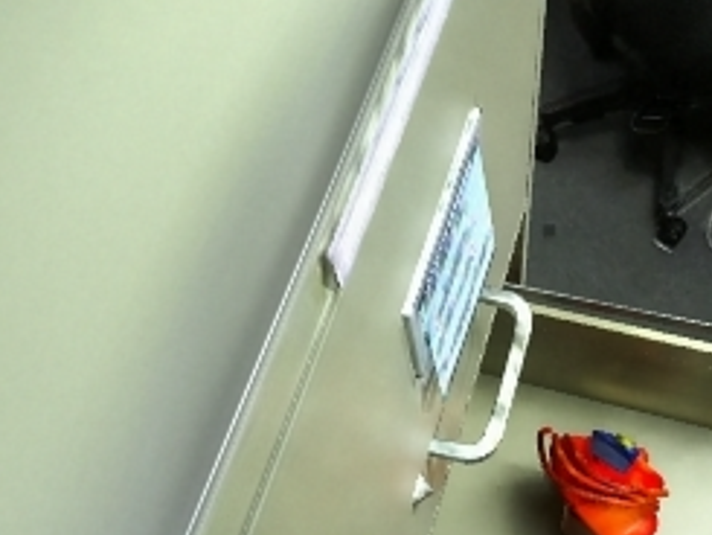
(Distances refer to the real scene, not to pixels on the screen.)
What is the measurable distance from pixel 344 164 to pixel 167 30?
62 millimetres

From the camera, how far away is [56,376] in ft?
0.545

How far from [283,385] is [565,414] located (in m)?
0.656

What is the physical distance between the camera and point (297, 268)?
0.171 meters

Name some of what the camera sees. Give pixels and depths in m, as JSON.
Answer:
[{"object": "notice", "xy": [463, 245], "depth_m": 0.316}]

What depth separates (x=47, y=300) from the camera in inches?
6.91

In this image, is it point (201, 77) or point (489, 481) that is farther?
point (489, 481)

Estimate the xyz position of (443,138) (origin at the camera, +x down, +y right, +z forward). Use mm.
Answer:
(-41, 28, 269)

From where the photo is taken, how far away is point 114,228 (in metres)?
0.182

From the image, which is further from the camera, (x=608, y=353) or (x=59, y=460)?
(x=608, y=353)

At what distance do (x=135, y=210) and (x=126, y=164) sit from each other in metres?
0.013

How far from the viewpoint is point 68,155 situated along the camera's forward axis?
0.639ft

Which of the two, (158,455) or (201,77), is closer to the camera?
(158,455)

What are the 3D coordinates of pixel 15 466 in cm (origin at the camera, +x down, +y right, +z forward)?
(3.8, -6.4, 15.8)

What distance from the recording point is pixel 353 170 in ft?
0.620

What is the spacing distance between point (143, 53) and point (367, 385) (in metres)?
0.108

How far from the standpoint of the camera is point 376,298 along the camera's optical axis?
9.08 inches

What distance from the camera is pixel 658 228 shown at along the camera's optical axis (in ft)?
6.613
